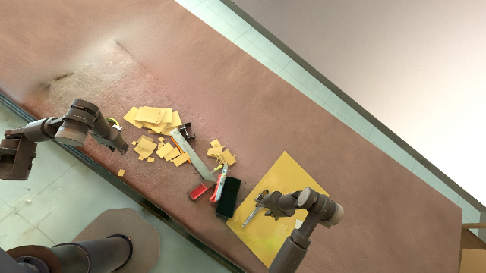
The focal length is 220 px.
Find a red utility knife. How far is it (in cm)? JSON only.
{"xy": [217, 191], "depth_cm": 90.8}
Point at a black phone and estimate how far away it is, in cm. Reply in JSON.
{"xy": [231, 188], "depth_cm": 93.7}
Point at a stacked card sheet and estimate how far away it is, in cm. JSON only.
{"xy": [174, 119], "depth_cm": 99.4}
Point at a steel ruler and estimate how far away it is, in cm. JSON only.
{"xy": [183, 144], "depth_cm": 96.0}
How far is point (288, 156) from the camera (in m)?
1.085
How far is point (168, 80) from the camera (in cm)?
106.8
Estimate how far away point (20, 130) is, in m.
0.617
